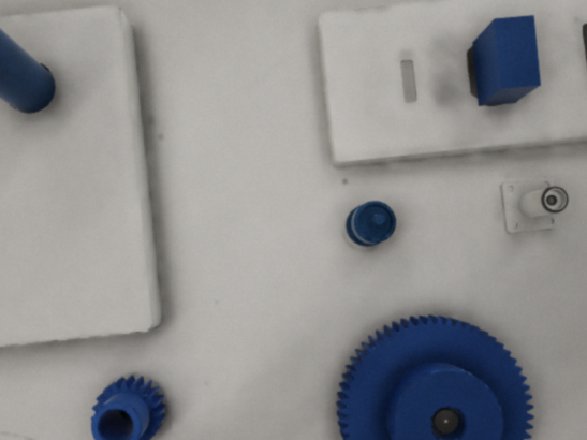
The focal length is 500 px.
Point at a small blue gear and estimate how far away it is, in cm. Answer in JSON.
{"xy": [131, 390], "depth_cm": 16.3}
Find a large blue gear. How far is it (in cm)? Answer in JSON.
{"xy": [389, 421], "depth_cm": 15.9}
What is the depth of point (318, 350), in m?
0.174
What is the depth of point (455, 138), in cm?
16.6
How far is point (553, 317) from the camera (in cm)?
17.4
